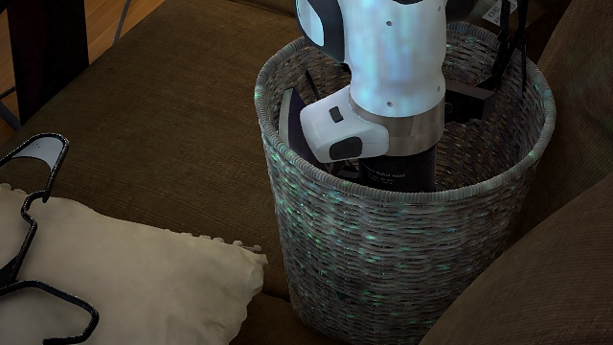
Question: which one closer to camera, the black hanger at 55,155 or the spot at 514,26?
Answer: black hanger at 55,155

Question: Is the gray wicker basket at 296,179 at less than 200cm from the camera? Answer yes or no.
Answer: Yes.

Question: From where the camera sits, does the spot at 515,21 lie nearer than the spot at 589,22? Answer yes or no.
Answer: No.

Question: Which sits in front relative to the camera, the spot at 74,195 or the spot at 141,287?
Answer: spot at 141,287

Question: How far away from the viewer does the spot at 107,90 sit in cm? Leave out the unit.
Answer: 171

